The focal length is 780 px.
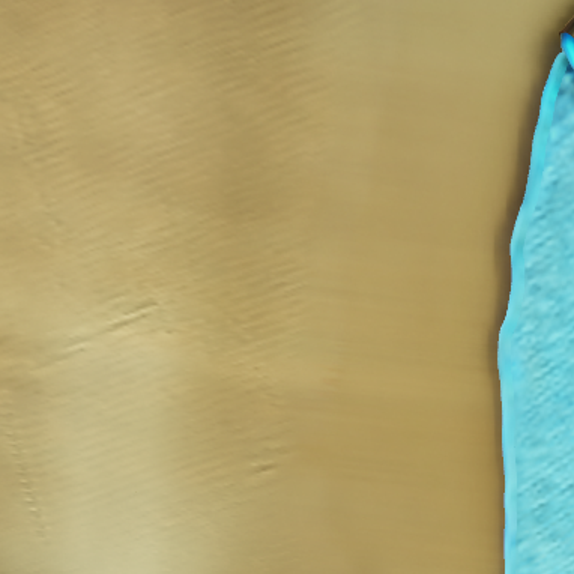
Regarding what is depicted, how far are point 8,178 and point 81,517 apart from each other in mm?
68

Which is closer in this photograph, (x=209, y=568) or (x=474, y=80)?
(x=474, y=80)

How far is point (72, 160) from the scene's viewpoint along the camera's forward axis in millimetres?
142

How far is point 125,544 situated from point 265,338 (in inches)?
2.11

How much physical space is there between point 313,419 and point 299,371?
0.010m

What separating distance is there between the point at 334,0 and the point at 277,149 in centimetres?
2.6

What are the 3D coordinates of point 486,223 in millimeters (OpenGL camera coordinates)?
(37, 12, -145)

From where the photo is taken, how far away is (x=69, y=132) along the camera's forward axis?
0.462ft

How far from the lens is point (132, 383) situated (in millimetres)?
152

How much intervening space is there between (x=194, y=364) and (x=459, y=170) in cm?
6.1

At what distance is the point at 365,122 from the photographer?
0.461 feet

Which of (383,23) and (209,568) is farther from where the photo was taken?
(209,568)

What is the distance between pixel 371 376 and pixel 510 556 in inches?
1.94

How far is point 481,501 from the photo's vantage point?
6.21 inches

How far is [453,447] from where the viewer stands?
0.155 meters

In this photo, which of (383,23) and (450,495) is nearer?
(383,23)

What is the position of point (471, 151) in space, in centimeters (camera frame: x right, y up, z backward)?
(3.3, 2.4, -14.2)

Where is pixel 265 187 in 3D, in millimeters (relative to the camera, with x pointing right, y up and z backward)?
(-4, 18, -143)

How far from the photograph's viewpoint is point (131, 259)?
0.479 feet

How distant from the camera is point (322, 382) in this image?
15.2 centimetres

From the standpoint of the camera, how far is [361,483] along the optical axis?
157 mm
